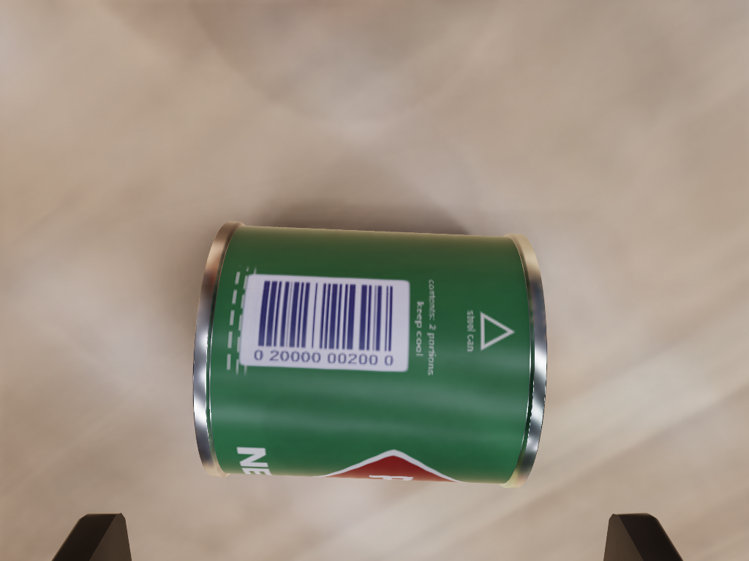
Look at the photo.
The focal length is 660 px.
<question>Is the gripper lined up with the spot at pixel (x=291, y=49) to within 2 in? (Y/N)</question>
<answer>N</answer>
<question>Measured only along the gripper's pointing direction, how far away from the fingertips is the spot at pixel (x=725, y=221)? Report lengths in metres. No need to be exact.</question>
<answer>0.09 m</answer>
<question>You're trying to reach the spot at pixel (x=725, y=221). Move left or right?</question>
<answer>right</answer>
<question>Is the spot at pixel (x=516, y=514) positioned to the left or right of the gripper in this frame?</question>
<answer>right</answer>
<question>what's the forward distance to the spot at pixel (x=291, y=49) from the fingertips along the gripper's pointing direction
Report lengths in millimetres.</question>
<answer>87 mm</answer>
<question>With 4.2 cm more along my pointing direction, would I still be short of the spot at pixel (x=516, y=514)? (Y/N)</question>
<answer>Y</answer>
